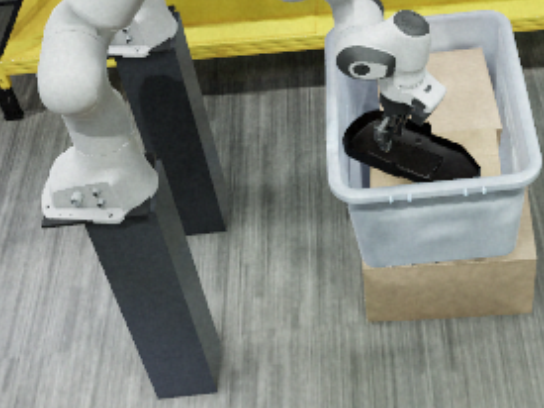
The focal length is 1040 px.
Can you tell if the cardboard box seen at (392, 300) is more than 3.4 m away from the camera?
no
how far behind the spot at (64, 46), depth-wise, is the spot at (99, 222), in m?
The gap is 0.28 m.
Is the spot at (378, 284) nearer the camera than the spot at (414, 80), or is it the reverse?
The spot at (414, 80) is closer to the camera.
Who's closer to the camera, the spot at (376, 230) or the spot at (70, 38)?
Looks like the spot at (70, 38).
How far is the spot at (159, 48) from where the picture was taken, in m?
2.39 m.
